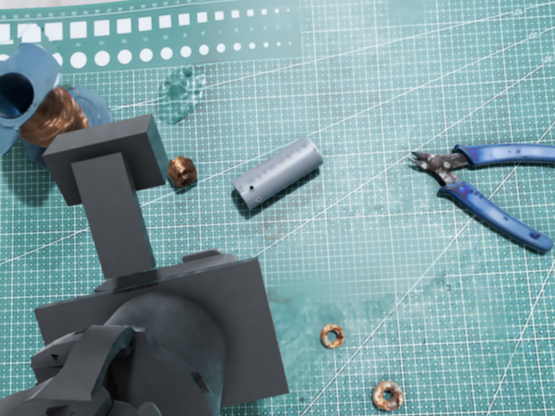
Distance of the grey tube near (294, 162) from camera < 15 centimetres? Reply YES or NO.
NO
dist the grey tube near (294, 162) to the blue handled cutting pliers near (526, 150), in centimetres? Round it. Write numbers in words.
eighteen centimetres
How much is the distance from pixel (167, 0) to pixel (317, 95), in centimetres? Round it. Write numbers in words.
fifteen centimetres
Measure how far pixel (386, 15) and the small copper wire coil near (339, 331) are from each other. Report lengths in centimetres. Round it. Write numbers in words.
twenty-five centimetres
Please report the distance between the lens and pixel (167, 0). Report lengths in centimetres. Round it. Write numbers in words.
thirty-six centimetres
